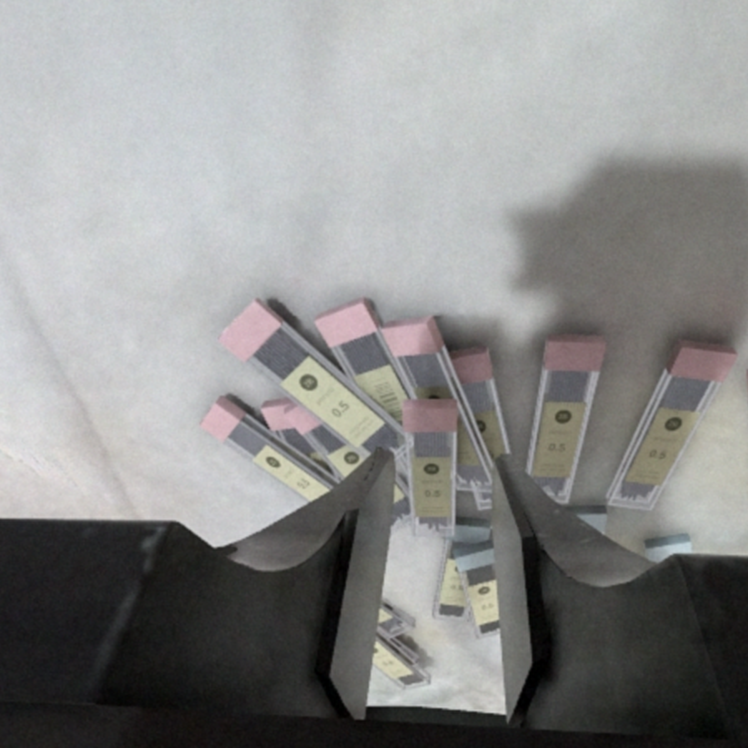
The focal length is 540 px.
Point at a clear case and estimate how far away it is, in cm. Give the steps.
Position in the image: (565, 383)
Edges: (535, 409), (588, 421)
Size in pixels = √((588 - 535)² + (421 - 409)²) = 54 px
Physical size ≈ 1.9 cm
Distance = focal length × physical size / size in pixels = 540 × 1.9 / 54 = 19.0 cm
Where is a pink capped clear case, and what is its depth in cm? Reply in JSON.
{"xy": [363, 334], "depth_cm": 17.5}
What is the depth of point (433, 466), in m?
0.194
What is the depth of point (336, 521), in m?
0.096
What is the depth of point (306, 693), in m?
0.078
